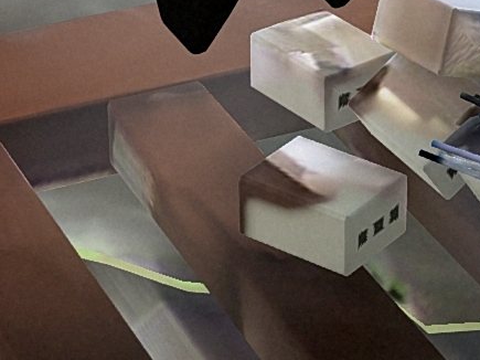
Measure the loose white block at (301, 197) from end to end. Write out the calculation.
Physical span ≈ 4.1 cm
Endpoints: (240, 175), (401, 234)
Span in pixels = √((401 − 240)² + (234 − 175)²) = 171 px
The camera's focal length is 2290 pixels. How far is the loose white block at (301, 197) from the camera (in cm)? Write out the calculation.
Distance from the camera = focal length × physical span ÷ span in pixels = 2290 × 4.1 ÷ 171 = 54.9 cm
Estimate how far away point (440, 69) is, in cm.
54.2
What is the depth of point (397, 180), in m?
0.536
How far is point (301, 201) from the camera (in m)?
0.529
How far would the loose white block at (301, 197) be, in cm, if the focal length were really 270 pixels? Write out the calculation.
Distance from the camera = focal length × physical span ÷ span in pixels = 270 × 4.1 ÷ 171 = 6.5 cm
